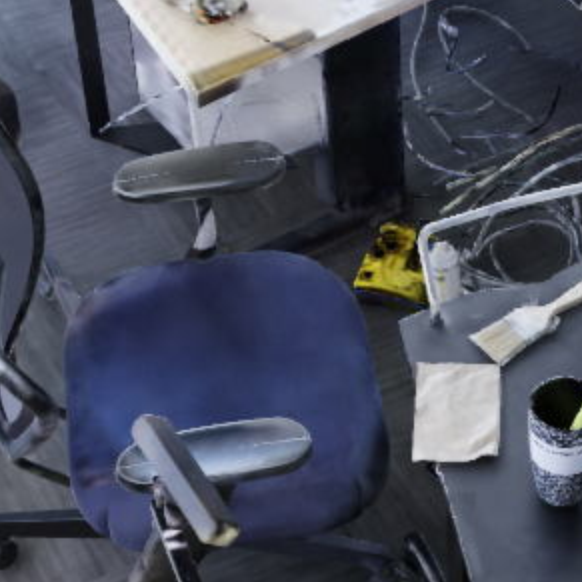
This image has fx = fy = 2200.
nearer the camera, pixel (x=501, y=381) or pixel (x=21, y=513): Pixel (x=501, y=381).
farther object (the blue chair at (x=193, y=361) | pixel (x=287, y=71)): Pixel (x=287, y=71).
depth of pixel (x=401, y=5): 3.3 metres.
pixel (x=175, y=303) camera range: 3.3 metres.
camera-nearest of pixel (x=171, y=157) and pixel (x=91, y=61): Pixel (x=171, y=157).
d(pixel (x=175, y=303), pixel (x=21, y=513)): 0.4 metres.
